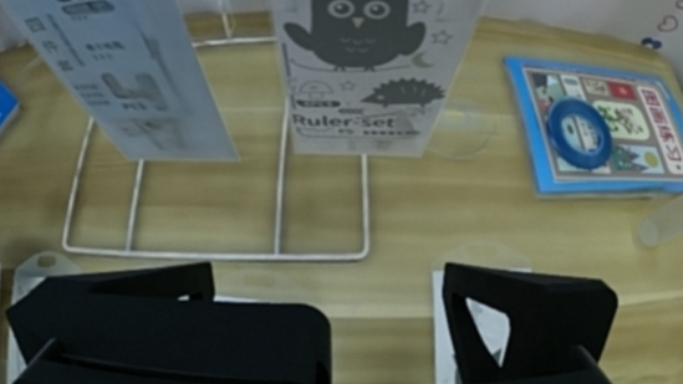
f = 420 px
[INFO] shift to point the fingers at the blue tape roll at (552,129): Right: 7.3in, up: 1.6in.
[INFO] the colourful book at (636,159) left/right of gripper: Right.
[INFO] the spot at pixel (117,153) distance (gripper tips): 10.5in.
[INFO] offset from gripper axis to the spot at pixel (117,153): Left: 7.5in, up: 0.8in.
